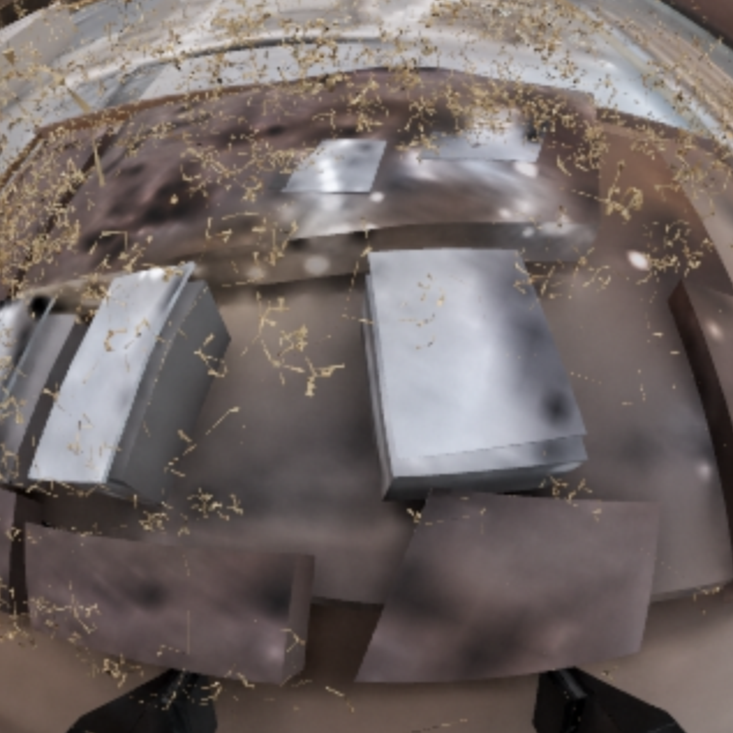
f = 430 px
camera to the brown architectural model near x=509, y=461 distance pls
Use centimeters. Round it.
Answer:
11 cm.
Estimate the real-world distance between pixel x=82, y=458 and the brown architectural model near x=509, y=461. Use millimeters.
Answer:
122 mm.
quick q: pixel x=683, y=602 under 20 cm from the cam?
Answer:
Yes.
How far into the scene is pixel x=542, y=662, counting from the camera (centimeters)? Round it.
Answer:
9 cm.
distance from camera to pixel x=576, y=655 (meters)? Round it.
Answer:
0.09 m.
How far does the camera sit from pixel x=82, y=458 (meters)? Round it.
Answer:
0.11 m.
